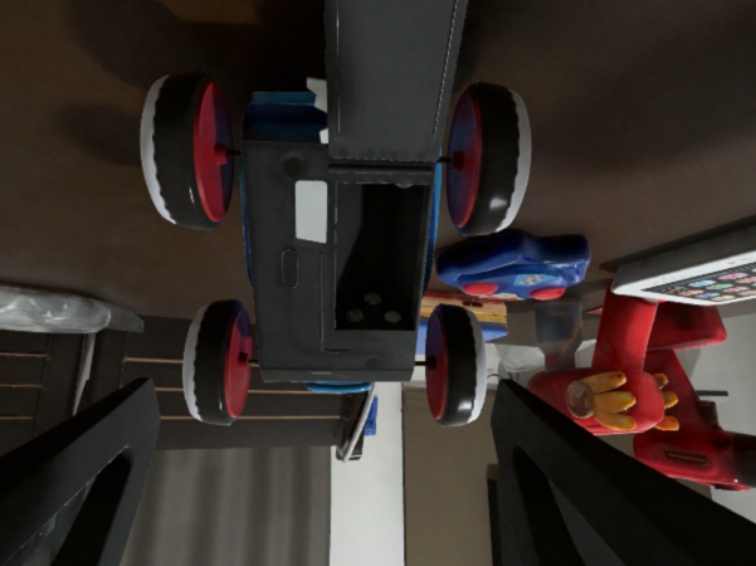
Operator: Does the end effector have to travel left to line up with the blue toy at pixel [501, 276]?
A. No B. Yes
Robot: A. No
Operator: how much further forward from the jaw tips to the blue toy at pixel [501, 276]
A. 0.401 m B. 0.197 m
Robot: B. 0.197 m
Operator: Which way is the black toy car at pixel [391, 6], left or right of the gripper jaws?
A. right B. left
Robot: A. right
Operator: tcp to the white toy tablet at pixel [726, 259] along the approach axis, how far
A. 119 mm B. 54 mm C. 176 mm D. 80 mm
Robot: C. 176 mm
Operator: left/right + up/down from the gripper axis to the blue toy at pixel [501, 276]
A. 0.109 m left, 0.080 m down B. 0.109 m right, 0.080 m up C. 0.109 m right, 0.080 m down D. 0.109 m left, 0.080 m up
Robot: C. 0.109 m right, 0.080 m down
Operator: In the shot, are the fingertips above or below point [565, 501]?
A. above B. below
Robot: A. above
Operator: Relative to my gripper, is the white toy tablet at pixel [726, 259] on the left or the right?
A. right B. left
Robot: A. right
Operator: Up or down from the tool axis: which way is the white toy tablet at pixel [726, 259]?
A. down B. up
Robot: A. down
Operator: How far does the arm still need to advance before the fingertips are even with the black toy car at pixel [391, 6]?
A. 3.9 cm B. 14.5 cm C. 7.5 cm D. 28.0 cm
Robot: A. 3.9 cm
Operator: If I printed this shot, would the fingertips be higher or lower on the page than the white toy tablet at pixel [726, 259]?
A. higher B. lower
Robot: B. lower
